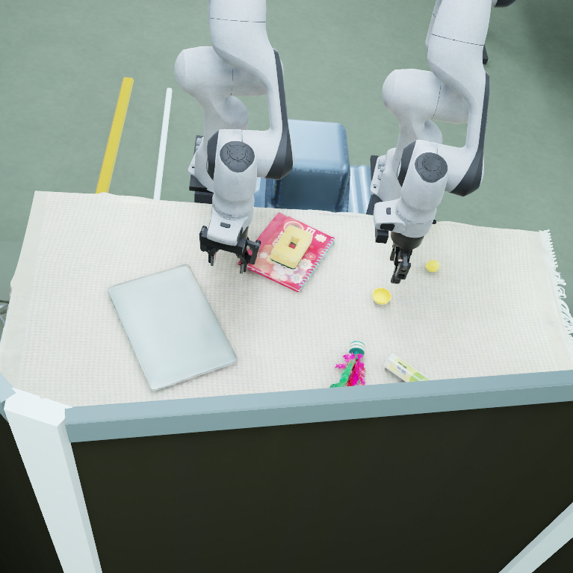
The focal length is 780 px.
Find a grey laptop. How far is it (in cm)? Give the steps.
Location: (178, 308)
Edge pixels: (130, 343), (210, 307)
Size in pixels = √((210 − 130)² + (343 − 307)²) = 88 px
Physical size ≈ 21.0 cm
Distance = focal length × physical size / size in pixels = 780 × 21.0 / 88 = 186.1 cm
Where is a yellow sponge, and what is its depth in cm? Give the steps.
Location: (282, 255)
Edge pixels: (279, 239), (303, 254)
Size in pixels = √((303 − 279)² + (254 − 239)²) = 28 px
Physical size ≈ 7.3 cm
Distance = focal length × physical size / size in pixels = 780 × 7.3 / 28 = 203.4 cm
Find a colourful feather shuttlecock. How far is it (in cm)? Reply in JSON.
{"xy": [356, 349], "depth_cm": 183.4}
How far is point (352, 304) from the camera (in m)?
1.951
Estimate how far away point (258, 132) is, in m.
1.629
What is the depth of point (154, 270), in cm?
192.8
